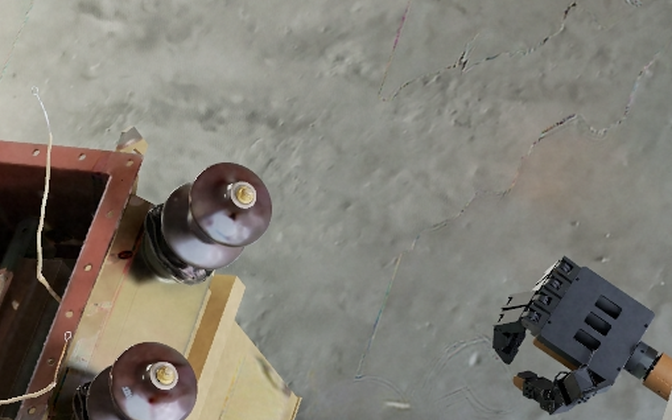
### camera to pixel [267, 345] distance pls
5.51 m

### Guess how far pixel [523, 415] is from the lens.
5.22 m

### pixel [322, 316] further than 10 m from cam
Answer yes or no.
no

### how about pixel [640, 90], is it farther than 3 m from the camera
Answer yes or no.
yes

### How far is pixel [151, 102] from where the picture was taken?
5.94 m

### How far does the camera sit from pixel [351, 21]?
5.85 m

